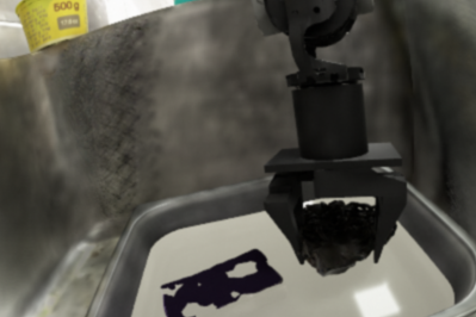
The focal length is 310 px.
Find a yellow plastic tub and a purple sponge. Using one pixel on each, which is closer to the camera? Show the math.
Yellow plastic tub: at (62, 2), depth ≈ 33.2 cm
Purple sponge: at (264, 279), depth ≈ 27.5 cm
Depths: 27.5 < 33.2
Answer: purple sponge
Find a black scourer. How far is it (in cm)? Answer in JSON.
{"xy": [331, 238], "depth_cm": 25.6}
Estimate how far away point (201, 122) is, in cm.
40.9
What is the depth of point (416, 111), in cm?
33.5
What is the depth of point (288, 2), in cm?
18.0
